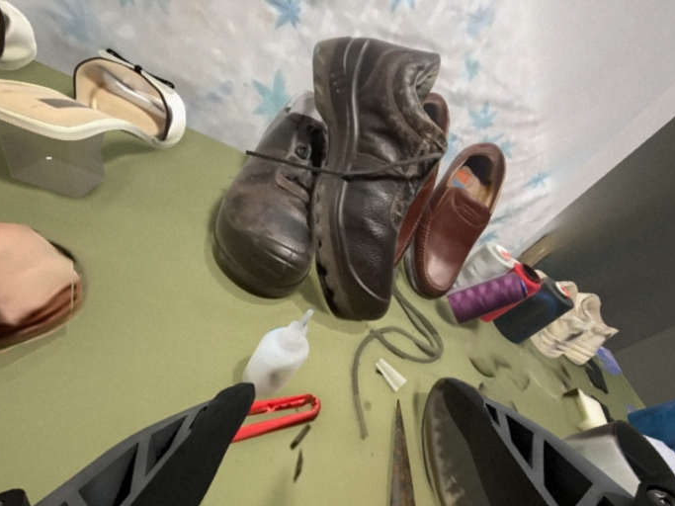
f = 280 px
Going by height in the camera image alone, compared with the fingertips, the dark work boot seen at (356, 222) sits higher.
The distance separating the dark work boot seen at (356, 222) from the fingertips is 0.174 m.
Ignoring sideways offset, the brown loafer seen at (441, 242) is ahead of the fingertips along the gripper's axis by 0.316 m.
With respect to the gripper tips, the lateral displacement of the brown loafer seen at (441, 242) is 0.115 m right.
